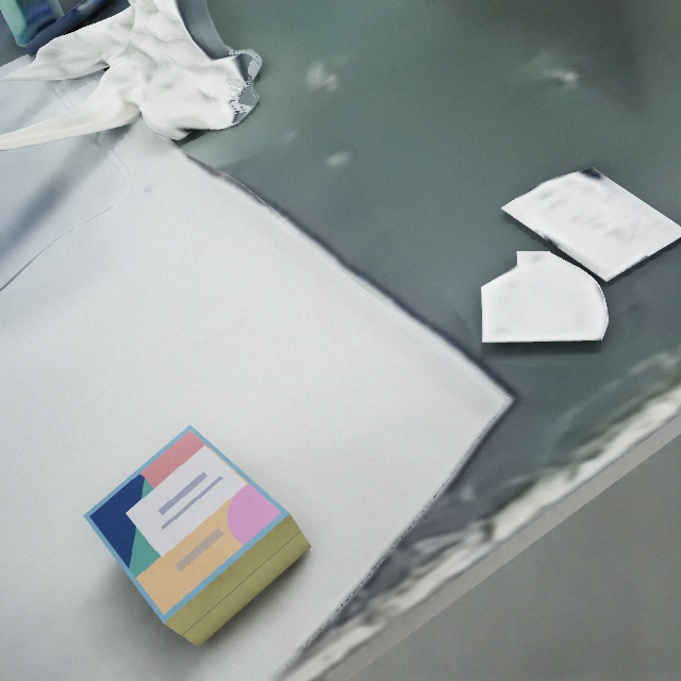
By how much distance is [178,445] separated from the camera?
265mm

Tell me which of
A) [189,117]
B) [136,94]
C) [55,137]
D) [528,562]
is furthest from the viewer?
[528,562]

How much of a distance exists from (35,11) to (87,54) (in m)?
0.071

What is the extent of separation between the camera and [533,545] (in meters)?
1.017

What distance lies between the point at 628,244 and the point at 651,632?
783 millimetres

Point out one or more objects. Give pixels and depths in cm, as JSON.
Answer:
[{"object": "white paper note", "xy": [564, 205], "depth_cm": 33.4}, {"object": "colourful small box", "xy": [178, 541], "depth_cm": 24.4}]

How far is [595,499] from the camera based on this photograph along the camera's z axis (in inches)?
40.81

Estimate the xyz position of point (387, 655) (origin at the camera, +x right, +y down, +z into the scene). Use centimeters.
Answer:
(6.3, 41.7, 97.1)

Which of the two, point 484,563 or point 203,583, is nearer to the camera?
point 203,583

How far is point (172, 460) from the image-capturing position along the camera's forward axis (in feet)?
0.860

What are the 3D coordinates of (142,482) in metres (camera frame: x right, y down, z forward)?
(-0.070, 0.050, 0.259)

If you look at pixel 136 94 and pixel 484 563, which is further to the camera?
pixel 136 94

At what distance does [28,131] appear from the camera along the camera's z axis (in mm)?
392

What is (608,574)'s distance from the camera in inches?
38.45

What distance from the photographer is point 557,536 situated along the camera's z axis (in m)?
1.017

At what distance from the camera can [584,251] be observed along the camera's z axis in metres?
0.318

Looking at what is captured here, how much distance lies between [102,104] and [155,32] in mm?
55

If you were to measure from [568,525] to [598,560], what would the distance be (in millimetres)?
59
